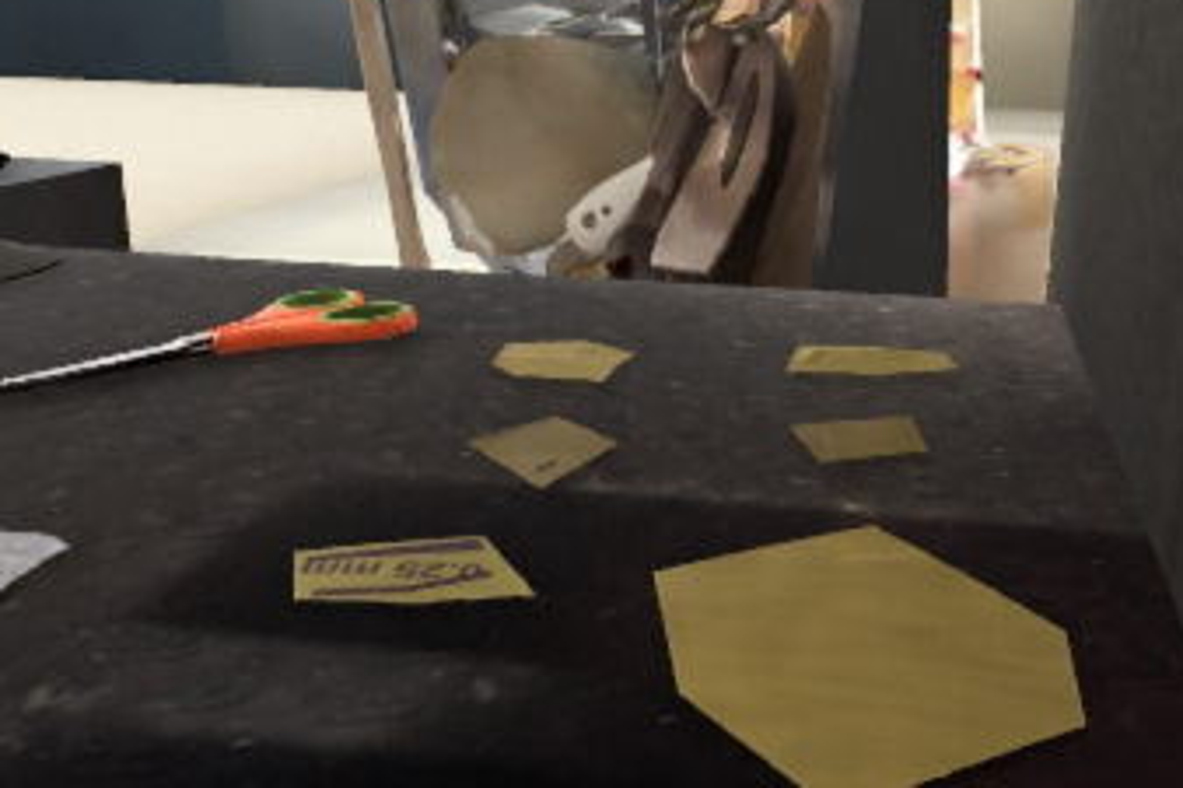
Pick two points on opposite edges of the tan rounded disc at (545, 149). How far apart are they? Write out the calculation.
Real size: about 14.2 cm
Opposite edges: (427, 131), (636, 163)
Apparent size = sqrt((636 - 427)^2 + (163 - 131)^2) = 211 px
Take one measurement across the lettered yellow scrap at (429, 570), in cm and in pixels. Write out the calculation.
Real size: about 3.6 cm
Opposite edges: (294, 579), (510, 566)
Apparent size = sqrt((510 - 294)^2 + (579 - 566)^2) = 216 px
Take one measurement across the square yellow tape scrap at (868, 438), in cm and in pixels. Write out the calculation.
Real size: about 2.8 cm
Opposite edges: (805, 444), (919, 434)
Apparent size = sqrt((919 - 805)^2 + (444 - 434)^2) = 114 px
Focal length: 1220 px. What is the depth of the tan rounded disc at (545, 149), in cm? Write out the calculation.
Distance = focal length * real size / apparent size = 1220 * 14.2 / 211 = 82.1 cm
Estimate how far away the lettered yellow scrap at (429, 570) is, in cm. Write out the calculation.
Distance = focal length * real size / apparent size = 1220 * 3.6 / 216 = 20.3 cm
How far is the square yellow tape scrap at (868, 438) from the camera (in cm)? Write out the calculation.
Distance = focal length * real size / apparent size = 1220 * 2.8 / 114 = 30.0 cm
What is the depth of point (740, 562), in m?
0.219
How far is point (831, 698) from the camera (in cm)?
17.6
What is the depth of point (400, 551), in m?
0.220
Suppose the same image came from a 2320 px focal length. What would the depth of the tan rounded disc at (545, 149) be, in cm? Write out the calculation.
Distance = focal length * real size / apparent size = 2320 * 14.2 / 211 = 156.1 cm
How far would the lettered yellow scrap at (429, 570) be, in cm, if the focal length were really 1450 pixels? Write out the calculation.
Distance = focal length * real size / apparent size = 1450 * 3.6 / 216 = 24.2 cm
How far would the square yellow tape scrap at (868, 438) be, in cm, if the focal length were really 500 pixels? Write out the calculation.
Distance = focal length * real size / apparent size = 500 * 2.8 / 114 = 12.3 cm
